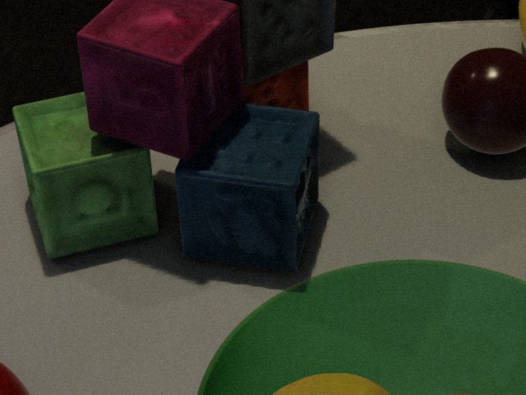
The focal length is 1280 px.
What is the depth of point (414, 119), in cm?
67.6
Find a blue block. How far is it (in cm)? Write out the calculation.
Location: (267, 188)
Edge pixels: (236, 264), (256, 104)
Size in the image = √((256 − 236)² + (264 − 104)²) = 161 px
Real size ≈ 7.5 cm
Distance = focal length × real size ÷ size in the image = 1280 × 7.5 ÷ 161 = 59.6 cm
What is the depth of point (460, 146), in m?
0.658
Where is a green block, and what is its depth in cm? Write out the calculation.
Location: (58, 147)
Edge pixels: (73, 94), (104, 245)
Size in the image = √((104 − 73)² + (245 − 94)²) = 154 px
Real size ≈ 7.5 cm
Distance = focal length × real size ÷ size in the image = 1280 × 7.5 ÷ 154 = 62.3 cm
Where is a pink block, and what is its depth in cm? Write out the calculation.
Location: (143, 41)
Edge pixels: (82, 77), (241, 69)
Size in the image = √((241 − 82)² + (77 − 69)²) = 159 px
Real size ≈ 7.4 cm
Distance = focal length × real size ÷ size in the image = 1280 × 7.4 ÷ 159 = 59.6 cm
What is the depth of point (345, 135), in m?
0.669
